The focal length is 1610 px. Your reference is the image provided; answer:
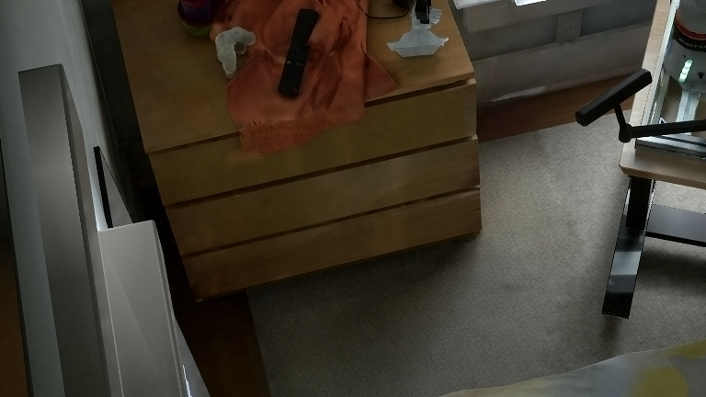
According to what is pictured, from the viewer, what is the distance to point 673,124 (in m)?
3.181

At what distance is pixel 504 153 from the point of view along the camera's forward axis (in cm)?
465.0

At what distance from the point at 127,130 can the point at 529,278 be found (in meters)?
1.185

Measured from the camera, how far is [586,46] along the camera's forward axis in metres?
4.680

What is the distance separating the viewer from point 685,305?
169.38 inches

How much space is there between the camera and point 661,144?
3.696 meters

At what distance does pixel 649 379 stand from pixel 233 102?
116.9cm

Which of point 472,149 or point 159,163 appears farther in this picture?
point 472,149

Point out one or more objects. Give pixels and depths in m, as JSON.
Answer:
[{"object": "white paper wipe", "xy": [415, 41], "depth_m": 3.817}, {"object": "dresser drawer", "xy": [322, 199], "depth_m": 4.118}]

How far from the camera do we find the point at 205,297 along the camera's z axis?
14.391 feet

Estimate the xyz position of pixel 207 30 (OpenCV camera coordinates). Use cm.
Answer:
(-35.5, -40.8, 393.1)

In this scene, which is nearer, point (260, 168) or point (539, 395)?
point (539, 395)

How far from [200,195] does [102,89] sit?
0.512 m

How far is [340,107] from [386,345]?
787 millimetres

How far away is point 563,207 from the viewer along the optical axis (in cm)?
452.3

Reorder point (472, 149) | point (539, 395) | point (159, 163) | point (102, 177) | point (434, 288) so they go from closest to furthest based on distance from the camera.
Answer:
point (102, 177)
point (539, 395)
point (159, 163)
point (472, 149)
point (434, 288)

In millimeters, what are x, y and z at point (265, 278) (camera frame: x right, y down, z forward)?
(-236, 216, 4340)

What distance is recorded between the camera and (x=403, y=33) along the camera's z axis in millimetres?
3930
